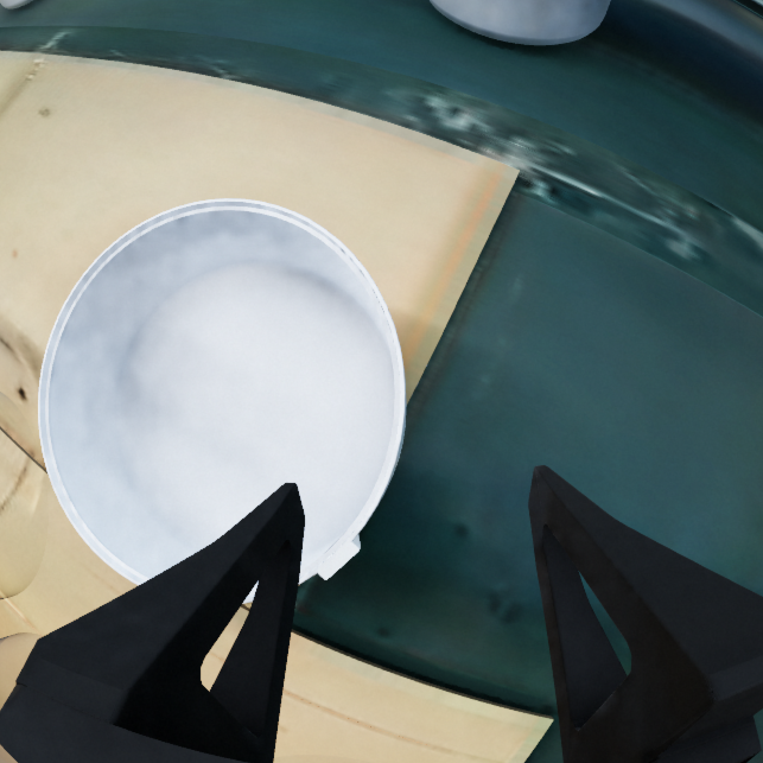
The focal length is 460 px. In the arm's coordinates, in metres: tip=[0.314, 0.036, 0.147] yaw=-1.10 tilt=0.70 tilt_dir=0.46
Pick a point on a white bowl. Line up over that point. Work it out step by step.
White bowl: at (191, 372)
Where the gripper would land: (415, 472)
Offset right in the picture ~ -0.127 m
Offset up in the picture ~ 0.055 m
Picture right, in the arm's axes = (cos(yaw), sin(yaw)) = (cos(-1.10), sin(-1.10)) = (0.454, -0.891)
Picture up, in the arm's axes = (-sin(yaw), cos(yaw)) = (0.891, 0.454)
Move = offset right * picture right + offset up * picture up = -0.127 * (0.454, -0.891) + 0.055 * (0.891, 0.454) = (-0.009, 0.138) m
Goal = tip + move = (0.314, 0.036) + (-0.009, 0.138) = (0.305, 0.174) m
Distance to move = sqrt((-0.009)**2 + 0.138**2) = 0.138 m
Already lined up (within 0.02 m)? 0.138 >= 0.02, so no
